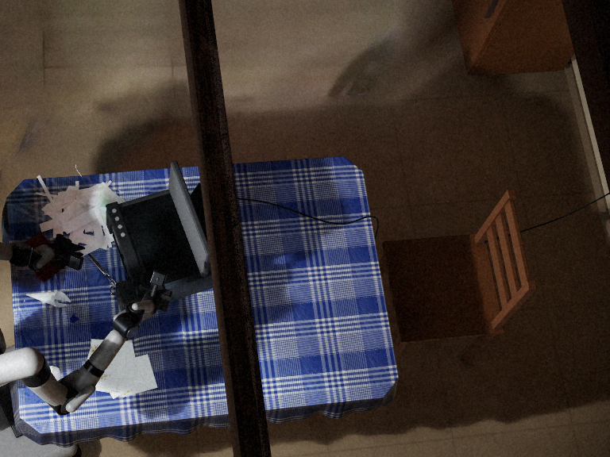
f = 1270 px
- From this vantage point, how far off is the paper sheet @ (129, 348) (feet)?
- 13.7 feet
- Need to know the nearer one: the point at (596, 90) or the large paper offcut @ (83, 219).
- the point at (596, 90)
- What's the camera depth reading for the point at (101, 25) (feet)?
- 18.0 feet
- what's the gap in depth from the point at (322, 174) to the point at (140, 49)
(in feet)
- 3.0 feet
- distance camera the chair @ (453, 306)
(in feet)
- 15.4 feet
